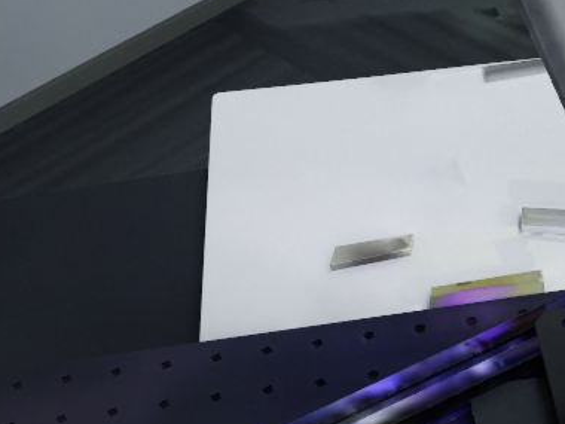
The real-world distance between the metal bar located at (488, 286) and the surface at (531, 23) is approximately 30.1 cm.
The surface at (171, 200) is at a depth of 73.0 cm.
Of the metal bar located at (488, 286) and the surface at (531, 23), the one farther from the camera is the metal bar located at (488, 286).
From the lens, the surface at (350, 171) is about 71.5 cm away.
